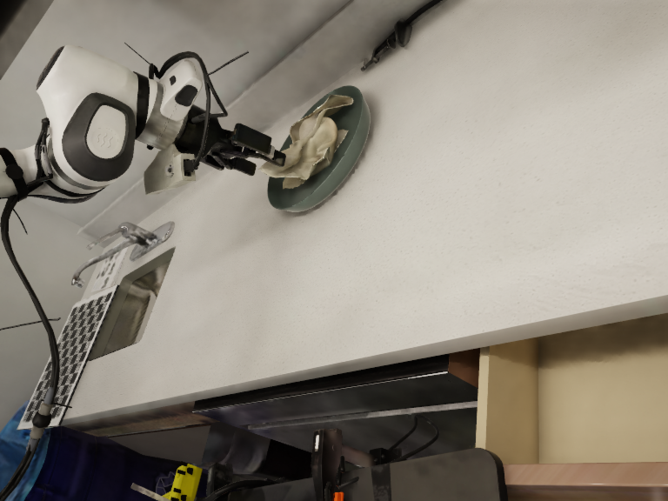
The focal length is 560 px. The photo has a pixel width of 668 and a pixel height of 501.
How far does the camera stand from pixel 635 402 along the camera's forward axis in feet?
1.892

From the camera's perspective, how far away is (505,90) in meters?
0.712

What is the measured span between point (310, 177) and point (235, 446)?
3.548ft

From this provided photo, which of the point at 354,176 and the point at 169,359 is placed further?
the point at 169,359

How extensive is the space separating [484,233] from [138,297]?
1.264 m

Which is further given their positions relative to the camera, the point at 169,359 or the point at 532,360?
the point at 169,359

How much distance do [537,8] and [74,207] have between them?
1526 mm

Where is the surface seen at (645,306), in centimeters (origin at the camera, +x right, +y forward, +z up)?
(25.5, 46.2, -4.6)

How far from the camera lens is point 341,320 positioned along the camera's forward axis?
741mm

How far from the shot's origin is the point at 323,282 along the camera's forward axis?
2.684 ft

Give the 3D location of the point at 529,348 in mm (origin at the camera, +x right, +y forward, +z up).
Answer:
(234, 676, -117)

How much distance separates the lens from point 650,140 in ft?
1.701

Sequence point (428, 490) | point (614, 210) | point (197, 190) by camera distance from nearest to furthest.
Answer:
1. point (614, 210)
2. point (428, 490)
3. point (197, 190)

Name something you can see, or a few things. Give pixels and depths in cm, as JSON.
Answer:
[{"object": "black clamp mount", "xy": [403, 32], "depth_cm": 96.9}, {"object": "beige kitchen towel", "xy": [319, 132], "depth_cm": 94.6}]

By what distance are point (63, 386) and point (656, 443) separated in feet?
4.680

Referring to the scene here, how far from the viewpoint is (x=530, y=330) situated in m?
0.535

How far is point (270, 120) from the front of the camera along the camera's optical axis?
4.160 feet

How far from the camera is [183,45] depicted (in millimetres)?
1144
